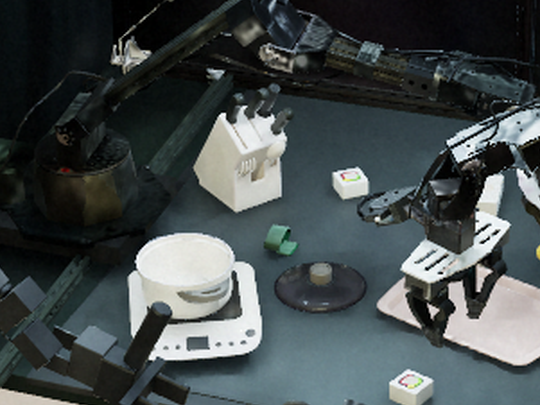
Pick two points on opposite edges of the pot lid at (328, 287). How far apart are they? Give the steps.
True size ≈ 11.5 cm
Opposite edges: (274, 287), (367, 287)
Apparent size = 367 - 274 = 93 px
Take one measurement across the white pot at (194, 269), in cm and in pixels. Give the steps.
True size ≈ 11.1 cm
Opposite edges: (138, 275), (231, 275)
Apparent size = 231 - 138 = 93 px
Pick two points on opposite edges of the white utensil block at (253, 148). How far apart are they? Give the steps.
True size ≈ 13.2 cm
Opposite edges: (226, 204), (269, 116)
Apparent size = √((269 - 226)² + (204 - 116)²) = 98 px
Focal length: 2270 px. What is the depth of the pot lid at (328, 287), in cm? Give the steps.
Depth = focal length · true size / apparent size = 2270 · 11.5 / 93 = 280.7 cm
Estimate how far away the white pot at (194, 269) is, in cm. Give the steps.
Depth = focal length · true size / apparent size = 2270 · 11.1 / 93 = 270.9 cm
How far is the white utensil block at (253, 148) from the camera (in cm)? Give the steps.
Depth = focal length · true size / apparent size = 2270 · 13.2 / 98 = 305.8 cm
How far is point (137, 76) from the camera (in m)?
2.814
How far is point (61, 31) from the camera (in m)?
3.129
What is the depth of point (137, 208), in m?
2.929
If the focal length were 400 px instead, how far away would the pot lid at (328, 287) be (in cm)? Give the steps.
Depth = focal length · true size / apparent size = 400 · 11.5 / 93 = 49.5 cm
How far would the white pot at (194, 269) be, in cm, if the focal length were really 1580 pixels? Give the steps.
Depth = focal length · true size / apparent size = 1580 · 11.1 / 93 = 188.6 cm
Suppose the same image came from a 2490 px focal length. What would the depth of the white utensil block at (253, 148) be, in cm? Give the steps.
Depth = focal length · true size / apparent size = 2490 · 13.2 / 98 = 335.4 cm
